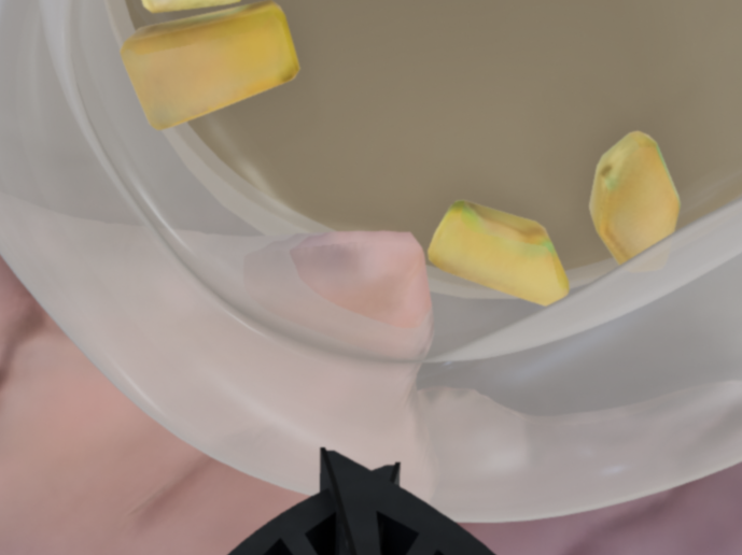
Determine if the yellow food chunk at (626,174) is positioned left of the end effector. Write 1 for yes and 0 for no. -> 0
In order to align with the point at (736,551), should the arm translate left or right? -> Right.
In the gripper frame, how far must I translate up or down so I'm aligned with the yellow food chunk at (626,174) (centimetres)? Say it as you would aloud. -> Up by two centimetres.
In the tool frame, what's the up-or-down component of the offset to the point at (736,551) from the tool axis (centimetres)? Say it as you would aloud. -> Down by five centimetres.
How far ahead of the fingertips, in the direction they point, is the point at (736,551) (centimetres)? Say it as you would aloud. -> Six centimetres.
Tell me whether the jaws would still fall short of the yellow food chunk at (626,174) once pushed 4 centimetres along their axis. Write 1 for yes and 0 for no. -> 1
